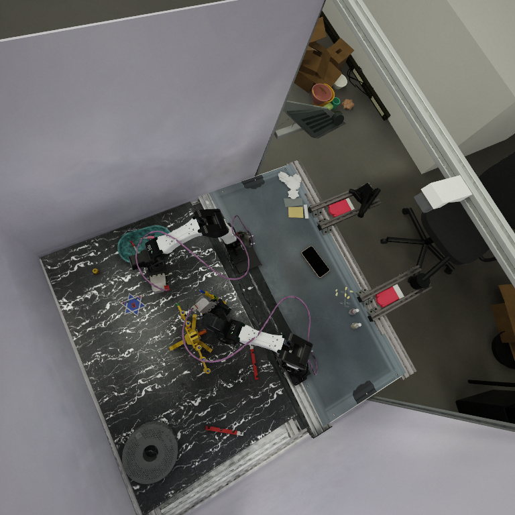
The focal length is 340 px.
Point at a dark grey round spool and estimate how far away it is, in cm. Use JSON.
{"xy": [143, 434], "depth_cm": 128.3}
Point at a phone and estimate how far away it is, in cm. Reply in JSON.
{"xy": [316, 263], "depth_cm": 169.5}
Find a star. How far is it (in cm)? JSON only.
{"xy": [136, 309], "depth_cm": 146.2}
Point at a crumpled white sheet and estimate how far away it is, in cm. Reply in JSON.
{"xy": [295, 186], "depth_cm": 179.5}
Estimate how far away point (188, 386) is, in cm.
142.4
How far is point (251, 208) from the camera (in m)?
1.717
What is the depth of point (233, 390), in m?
1.457
